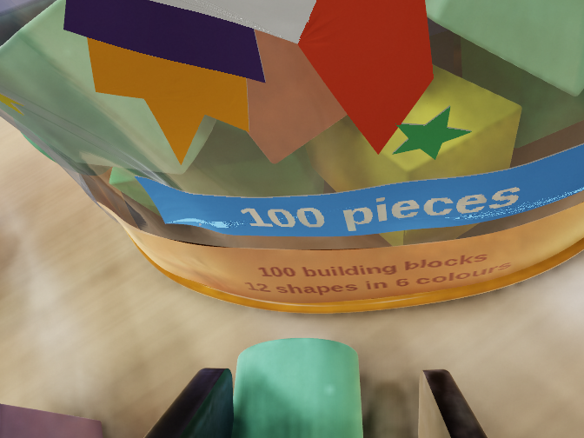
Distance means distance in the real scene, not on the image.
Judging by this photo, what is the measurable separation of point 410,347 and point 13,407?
11.7 centimetres

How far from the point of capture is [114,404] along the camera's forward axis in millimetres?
149

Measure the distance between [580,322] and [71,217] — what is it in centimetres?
23.3

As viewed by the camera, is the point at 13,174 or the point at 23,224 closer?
the point at 23,224

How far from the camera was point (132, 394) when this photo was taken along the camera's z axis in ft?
0.488

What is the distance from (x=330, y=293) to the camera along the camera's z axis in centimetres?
12.9

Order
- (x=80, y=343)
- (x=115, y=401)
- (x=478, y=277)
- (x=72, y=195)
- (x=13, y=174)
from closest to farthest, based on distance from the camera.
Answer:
(x=478, y=277) < (x=115, y=401) < (x=80, y=343) < (x=72, y=195) < (x=13, y=174)

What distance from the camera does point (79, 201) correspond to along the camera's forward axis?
22.8cm

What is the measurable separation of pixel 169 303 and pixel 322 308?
68mm

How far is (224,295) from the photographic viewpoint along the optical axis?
150mm

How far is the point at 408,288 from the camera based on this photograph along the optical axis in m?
0.121

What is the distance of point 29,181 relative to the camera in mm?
256

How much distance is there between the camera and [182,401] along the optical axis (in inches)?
3.18

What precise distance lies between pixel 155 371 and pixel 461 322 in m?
0.111

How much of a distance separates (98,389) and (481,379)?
5.37 inches

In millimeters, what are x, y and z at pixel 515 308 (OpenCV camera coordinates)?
(72, 29, 114)

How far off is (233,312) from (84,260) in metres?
0.089

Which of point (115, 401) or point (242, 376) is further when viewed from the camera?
point (115, 401)

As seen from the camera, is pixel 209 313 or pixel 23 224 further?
pixel 23 224

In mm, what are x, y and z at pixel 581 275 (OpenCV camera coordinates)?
(93, 18, 112)

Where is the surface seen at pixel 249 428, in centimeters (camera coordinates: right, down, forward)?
(-0.9, 4.9, 9.2)

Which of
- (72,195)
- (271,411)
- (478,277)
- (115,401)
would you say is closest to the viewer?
(271,411)

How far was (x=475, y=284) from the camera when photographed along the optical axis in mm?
118
